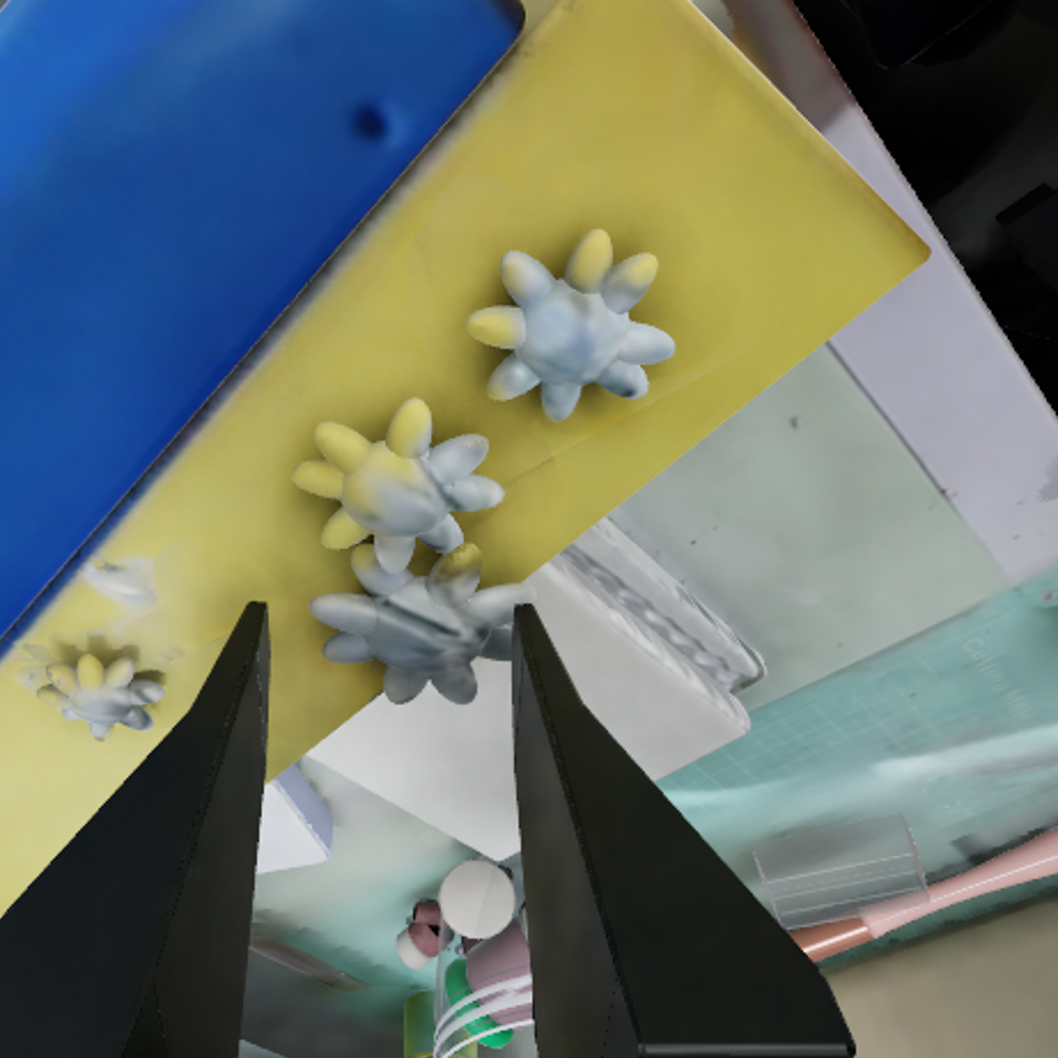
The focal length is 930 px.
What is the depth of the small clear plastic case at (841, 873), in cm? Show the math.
Real size ≈ 5.2 cm
Opposite edges: (764, 890), (919, 857)
Apparent size = √((919 - 764)² + (890 - 857)²) = 158 px
Depth = focal length × real size / apparent size = 930 × 5.2 / 158 = 30.6 cm
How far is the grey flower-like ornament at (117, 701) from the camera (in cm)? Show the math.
Real size ≈ 2.2 cm
Opposite edges: (61, 663), (153, 726)
Apparent size = √((153 - 61)² + (726 - 663)²) = 112 px
Depth = focal length × real size / apparent size = 930 × 2.2 / 112 = 18.3 cm
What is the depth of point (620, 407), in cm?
13.7
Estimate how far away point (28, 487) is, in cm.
14.6
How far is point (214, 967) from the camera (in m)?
0.122
